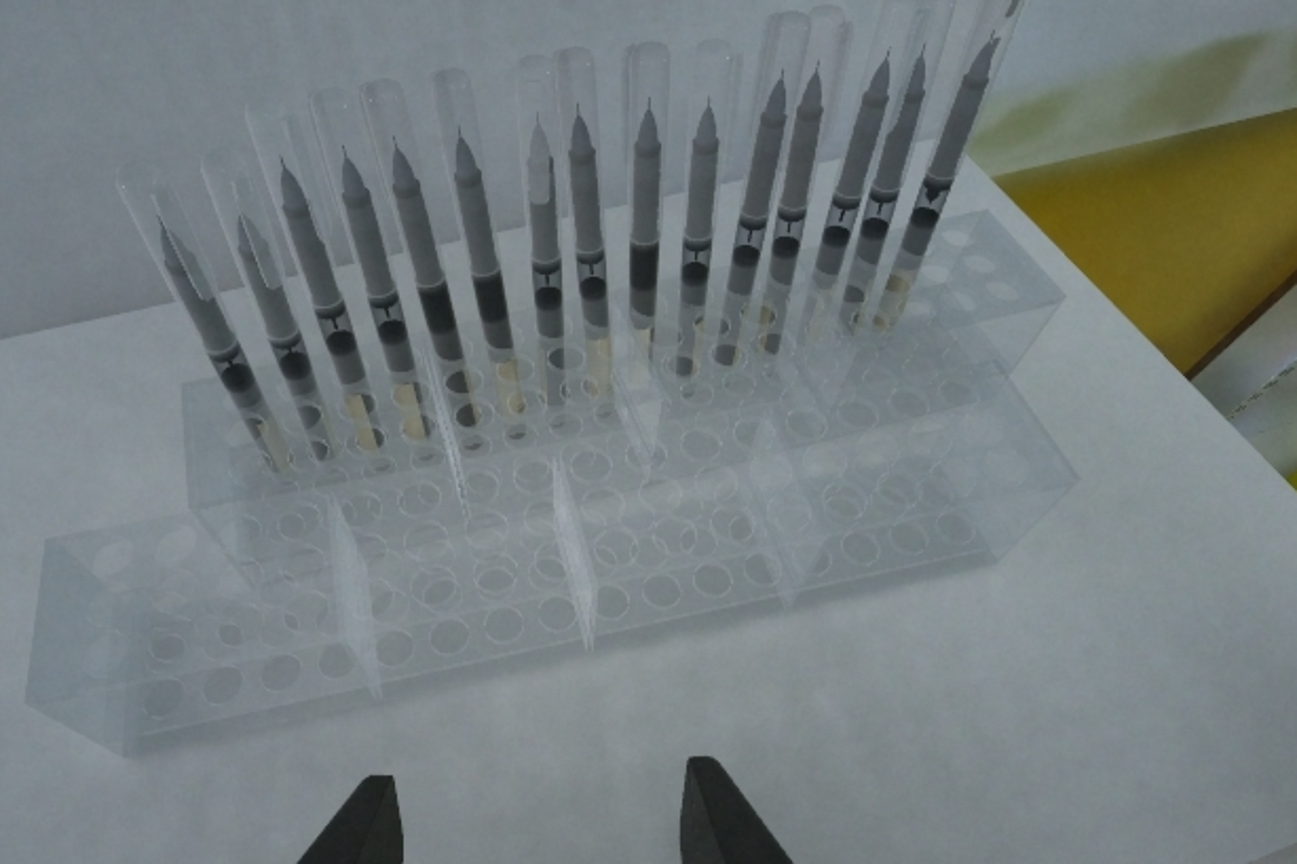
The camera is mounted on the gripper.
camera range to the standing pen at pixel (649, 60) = 202 mm
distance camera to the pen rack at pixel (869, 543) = 285 mm
